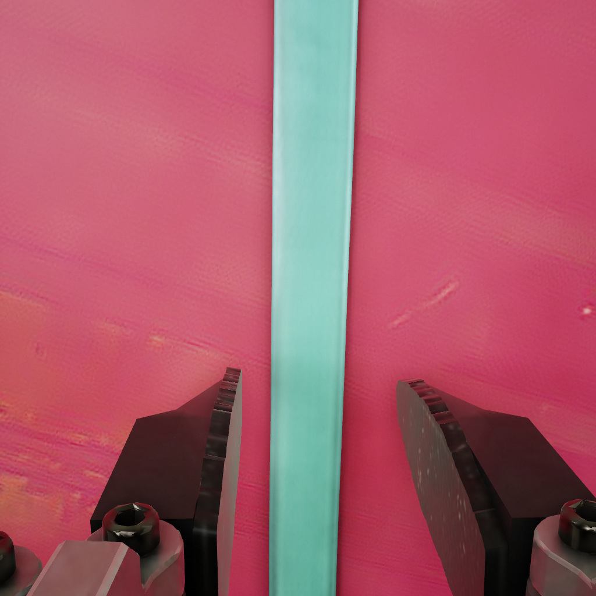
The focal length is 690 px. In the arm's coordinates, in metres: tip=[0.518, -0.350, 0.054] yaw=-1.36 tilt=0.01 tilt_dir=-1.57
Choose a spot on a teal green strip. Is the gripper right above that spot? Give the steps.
Teal green strip: at (307, 225)
Where the gripper would land: (314, 366)
Offset right in the image ≈ -0.002 m
Offset up in the image ≈ 0.030 m
Image right, in the arm's axes = (cos(yaw), sin(yaw)) = (cos(-1.36), sin(-1.36)) = (0.209, -0.978)
Image up, in the arm's axes = (-sin(yaw), cos(yaw)) = (0.978, 0.209)
Move = offset right * image right + offset up * image up = -0.002 * (0.209, -0.978) + 0.030 * (0.978, 0.209) = (0.029, 0.008) m
Target = tip + move = (0.518, -0.350) + (0.029, 0.008) = (0.547, -0.342) m
Length of the move = sqrt(0.029^2 + 0.008^2) = 0.030 m
Lined up (within 0.02 m)? 0.030 >= 0.02, so no
